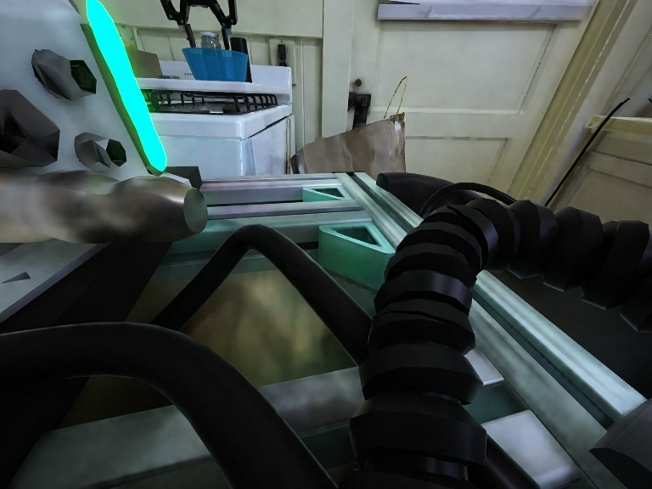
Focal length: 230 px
> Let me know whether the brown paper bag at (x=339, y=154) is farther from the camera than 30 centimetres.
yes
> When you look at this picture and think about how far things are from the camera, which would you say is nearer, pixel (x=100, y=205) or the wall outlet at (x=291, y=54)?
pixel (x=100, y=205)
> Depth estimate for pixel (x=5, y=65), please. Measure in cm.
7.8 centimetres
> does pixel (x=436, y=156) exceed 43 centimetres in distance from the camera
yes
> how far the wall outlet at (x=291, y=54) from pixel (x=545, y=97)
Measure in cm.
102.3 centimetres
> Report the depth value at pixel (x=565, y=111). Measure in cm.
90.7 centimetres
> How far would I have to move to get from the brown paper bag at (x=339, y=154) to pixel (x=565, y=111) in a straight line (cm)?
101.2 centimetres
